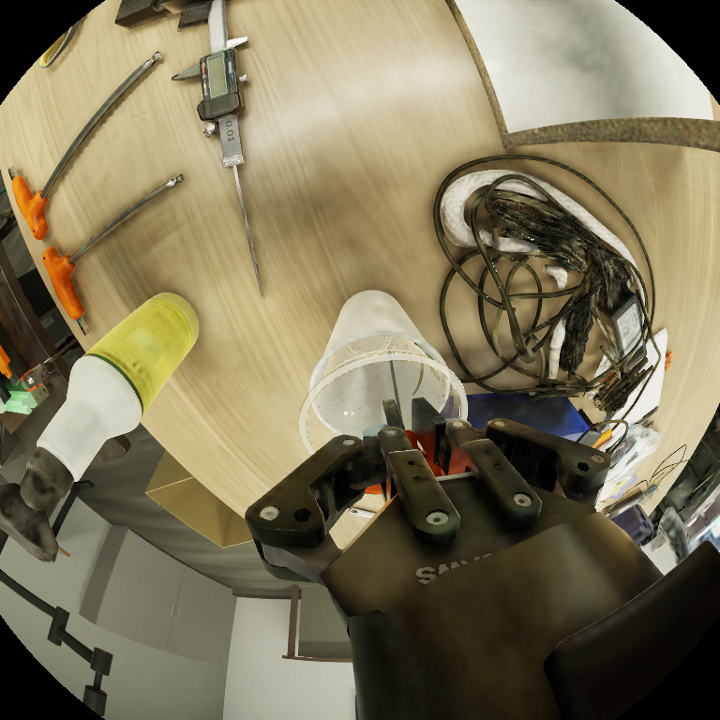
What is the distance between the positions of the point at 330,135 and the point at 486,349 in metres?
0.249

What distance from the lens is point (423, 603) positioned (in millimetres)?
36

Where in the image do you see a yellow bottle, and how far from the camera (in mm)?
(117, 359), 164 mm

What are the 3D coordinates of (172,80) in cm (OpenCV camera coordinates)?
(-15.4, -23.0, 13.8)

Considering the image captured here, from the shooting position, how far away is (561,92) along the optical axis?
14.3 centimetres

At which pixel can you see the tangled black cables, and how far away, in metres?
(610, 271), 0.222 metres

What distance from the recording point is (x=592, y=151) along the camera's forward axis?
0.180 meters

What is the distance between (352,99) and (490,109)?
11.3 centimetres

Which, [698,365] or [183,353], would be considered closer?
[183,353]

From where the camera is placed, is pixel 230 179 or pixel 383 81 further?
pixel 230 179

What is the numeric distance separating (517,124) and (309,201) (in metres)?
0.182

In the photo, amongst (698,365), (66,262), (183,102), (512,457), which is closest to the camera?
(512,457)

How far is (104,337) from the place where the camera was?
174mm

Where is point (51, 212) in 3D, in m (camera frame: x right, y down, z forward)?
(-0.349, -0.167, 0.184)

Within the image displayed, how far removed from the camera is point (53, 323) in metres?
0.843

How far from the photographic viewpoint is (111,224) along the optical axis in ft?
0.651

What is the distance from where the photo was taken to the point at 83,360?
0.485ft

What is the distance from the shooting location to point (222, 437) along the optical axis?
1.188 ft

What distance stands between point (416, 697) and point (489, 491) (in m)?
0.065
